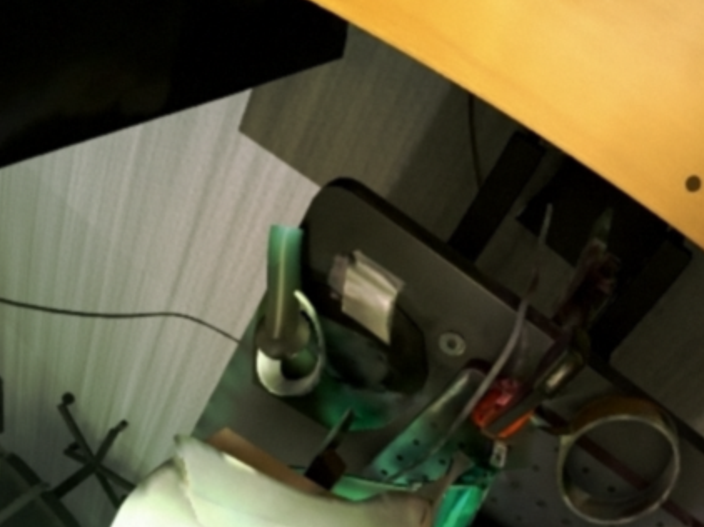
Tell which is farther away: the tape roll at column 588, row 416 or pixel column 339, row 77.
Farther: pixel column 339, row 77
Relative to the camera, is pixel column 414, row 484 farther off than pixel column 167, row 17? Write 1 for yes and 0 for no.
0
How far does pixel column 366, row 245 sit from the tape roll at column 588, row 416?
Best guess: 18 centimeters.
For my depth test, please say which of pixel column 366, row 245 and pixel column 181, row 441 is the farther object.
The farther one is pixel column 366, row 245.
